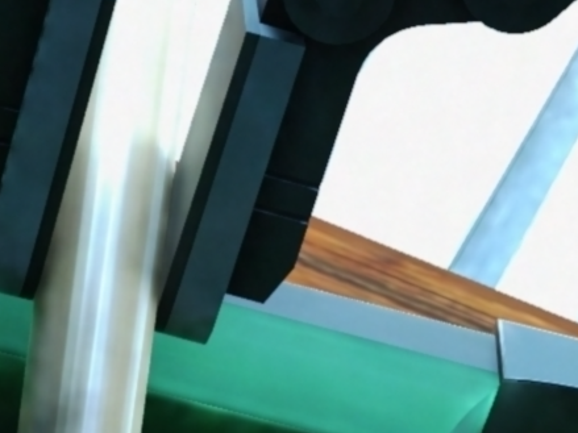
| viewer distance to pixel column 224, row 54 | 43.6 centimeters |
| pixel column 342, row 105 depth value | 43.1 centimeters |
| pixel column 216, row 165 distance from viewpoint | 42.8 centimeters |
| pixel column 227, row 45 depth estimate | 43.6 centimeters |
